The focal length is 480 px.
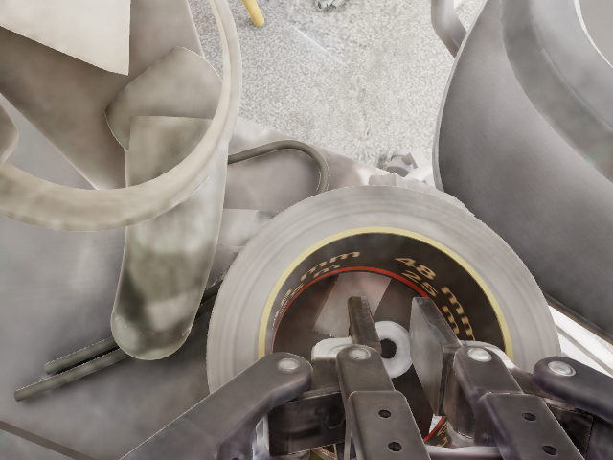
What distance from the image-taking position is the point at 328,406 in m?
0.12

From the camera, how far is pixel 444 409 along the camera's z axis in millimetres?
132

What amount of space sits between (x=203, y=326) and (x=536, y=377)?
0.13 meters

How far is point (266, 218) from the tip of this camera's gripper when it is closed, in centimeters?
7.8

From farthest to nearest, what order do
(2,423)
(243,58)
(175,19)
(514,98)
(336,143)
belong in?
(243,58)
(336,143)
(514,98)
(2,423)
(175,19)

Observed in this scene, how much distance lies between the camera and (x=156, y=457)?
85 millimetres

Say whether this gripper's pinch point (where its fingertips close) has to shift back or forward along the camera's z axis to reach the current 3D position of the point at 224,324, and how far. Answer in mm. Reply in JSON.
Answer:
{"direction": "back", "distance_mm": 18}

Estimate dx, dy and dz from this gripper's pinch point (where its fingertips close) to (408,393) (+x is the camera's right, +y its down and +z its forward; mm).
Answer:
(13, 34, 27)

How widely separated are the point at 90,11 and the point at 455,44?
0.38 m

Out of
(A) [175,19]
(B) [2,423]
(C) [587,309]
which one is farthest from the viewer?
(C) [587,309]

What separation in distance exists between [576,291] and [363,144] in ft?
3.05

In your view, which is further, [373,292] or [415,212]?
[373,292]

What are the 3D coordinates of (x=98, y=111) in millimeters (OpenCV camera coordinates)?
(-69, -39, 159)

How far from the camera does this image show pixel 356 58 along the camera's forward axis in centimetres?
130.5

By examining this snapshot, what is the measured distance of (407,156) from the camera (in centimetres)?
110.2

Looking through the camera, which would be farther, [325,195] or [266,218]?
[266,218]

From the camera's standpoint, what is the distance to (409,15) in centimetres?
136.6

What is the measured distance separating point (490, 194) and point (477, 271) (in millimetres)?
188

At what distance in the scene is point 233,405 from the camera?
0.10 m

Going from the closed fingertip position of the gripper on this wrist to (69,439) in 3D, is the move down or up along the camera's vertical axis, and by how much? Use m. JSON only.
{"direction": "down", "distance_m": 0.049}

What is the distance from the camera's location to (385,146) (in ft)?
3.96

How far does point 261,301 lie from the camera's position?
152 millimetres

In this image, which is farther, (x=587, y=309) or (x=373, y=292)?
(x=587, y=309)

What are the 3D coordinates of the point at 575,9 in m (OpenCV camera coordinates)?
(0.100, -0.083, 0.179)

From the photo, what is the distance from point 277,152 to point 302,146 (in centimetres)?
1.3

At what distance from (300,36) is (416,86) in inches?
13.78

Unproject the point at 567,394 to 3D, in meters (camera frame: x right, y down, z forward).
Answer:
(0.060, 0.038, 0.110)
